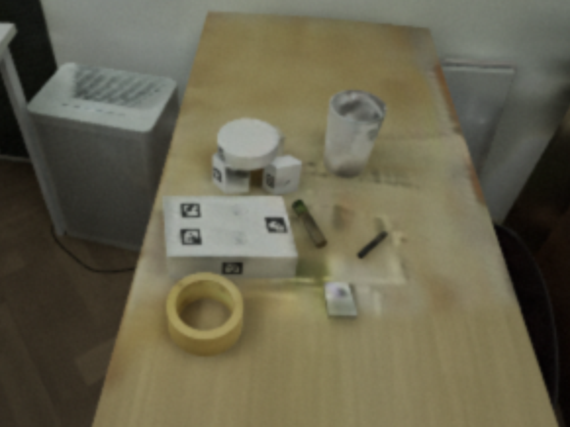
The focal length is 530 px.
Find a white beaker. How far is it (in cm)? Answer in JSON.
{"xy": [365, 116], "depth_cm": 90.2}
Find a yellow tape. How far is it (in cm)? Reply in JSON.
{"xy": [208, 284], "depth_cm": 72.4}
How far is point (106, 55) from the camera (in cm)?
155.2
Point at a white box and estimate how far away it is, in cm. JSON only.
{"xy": [269, 253], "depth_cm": 73.7}
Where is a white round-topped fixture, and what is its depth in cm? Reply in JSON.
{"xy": [236, 163], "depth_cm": 83.6}
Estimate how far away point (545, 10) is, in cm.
119.9
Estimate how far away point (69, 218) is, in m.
1.626
